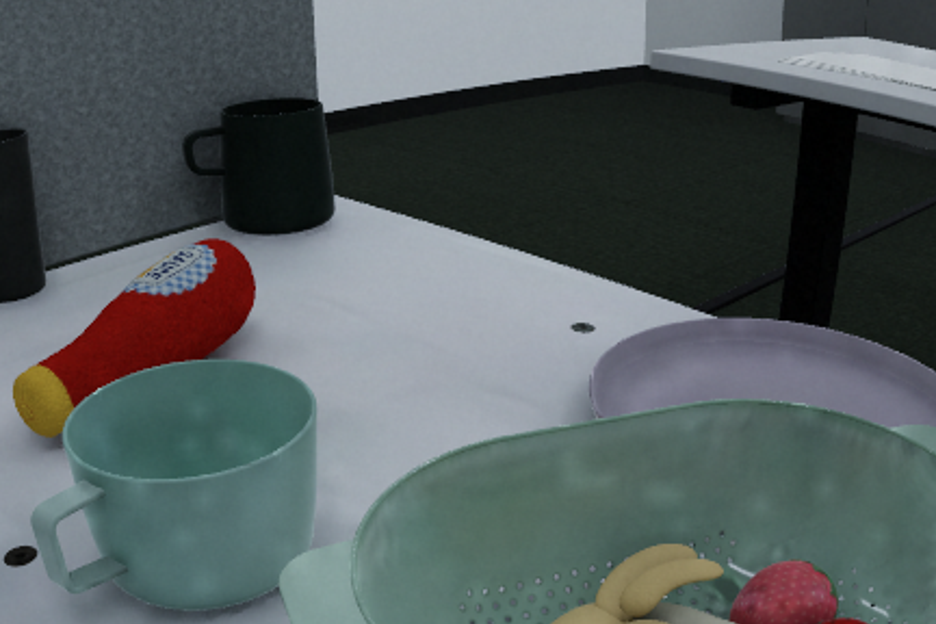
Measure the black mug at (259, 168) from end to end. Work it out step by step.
Actual size ≈ 12.4 cm
Edges: (208, 175), (329, 159)
Size in the image = √((329 − 208)² + (175 − 159)²) = 122 px
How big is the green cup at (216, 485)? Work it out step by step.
Actual size ≈ 11.5 cm
Edges: (72, 485), (315, 485)
Size in the image = 315 − 72 = 243 px
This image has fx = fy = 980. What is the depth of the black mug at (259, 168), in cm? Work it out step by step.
Depth = focal length × actual size ÷ size in the image = 980 × 12.4 ÷ 122 = 99.6 cm
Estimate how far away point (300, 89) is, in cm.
104.7
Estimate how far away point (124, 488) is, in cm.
42.0
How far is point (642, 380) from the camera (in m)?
0.659
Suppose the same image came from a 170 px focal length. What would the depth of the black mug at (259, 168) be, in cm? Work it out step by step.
Depth = focal length × actual size ÷ size in the image = 170 × 12.4 ÷ 122 = 17.3 cm
